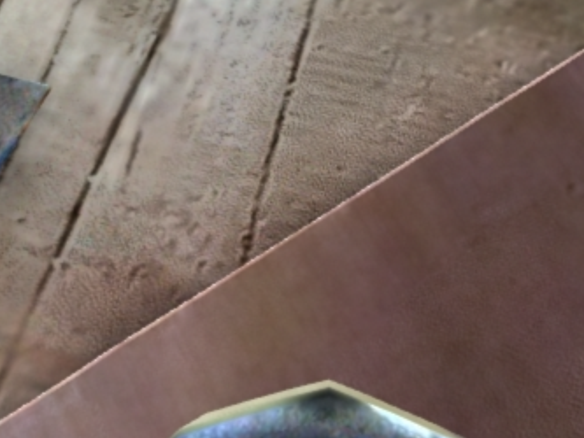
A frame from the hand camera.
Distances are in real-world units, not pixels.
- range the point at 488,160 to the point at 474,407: 0.068 meters
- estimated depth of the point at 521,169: 0.199 meters
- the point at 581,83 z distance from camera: 0.202 meters
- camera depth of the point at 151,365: 0.194 meters
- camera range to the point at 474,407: 0.189 meters
